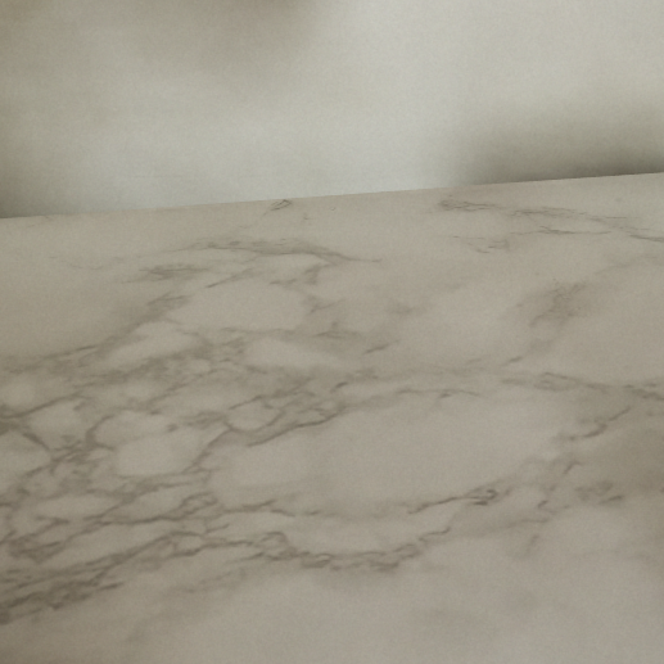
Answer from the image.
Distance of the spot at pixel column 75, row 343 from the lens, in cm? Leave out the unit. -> 43.5
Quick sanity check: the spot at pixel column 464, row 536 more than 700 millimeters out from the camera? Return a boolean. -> False
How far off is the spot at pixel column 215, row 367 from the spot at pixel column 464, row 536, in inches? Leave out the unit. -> 5.2
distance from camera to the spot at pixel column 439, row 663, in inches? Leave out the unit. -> 11.4
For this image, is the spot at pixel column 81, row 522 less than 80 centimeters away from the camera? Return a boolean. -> True
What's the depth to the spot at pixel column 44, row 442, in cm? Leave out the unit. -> 38.1
